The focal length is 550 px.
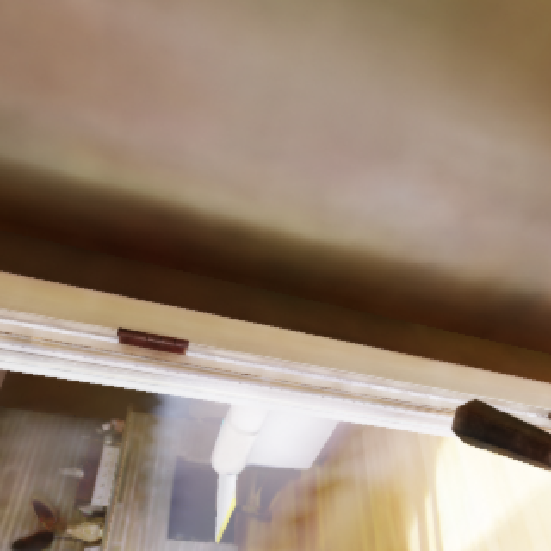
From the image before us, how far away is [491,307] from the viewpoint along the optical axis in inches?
38.02

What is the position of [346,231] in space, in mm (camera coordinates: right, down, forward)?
(117, -61, 868)

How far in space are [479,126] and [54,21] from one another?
52.1cm

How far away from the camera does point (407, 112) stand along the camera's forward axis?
74.9cm

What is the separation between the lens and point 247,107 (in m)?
0.753

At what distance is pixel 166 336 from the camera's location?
2.566ft

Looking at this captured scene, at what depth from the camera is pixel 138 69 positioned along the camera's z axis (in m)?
0.730

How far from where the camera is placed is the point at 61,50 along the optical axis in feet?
2.366

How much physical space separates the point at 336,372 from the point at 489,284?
0.325m

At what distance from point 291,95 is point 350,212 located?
0.619 ft

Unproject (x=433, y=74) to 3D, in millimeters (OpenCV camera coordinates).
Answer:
(202, -242, 718)

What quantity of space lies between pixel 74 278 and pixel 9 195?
0.442 ft

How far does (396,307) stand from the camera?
0.968m

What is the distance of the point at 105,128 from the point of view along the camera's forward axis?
2.549 ft

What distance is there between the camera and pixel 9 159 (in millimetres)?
808

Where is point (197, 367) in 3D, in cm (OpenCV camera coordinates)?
(-9.4, 12.0, 69.3)
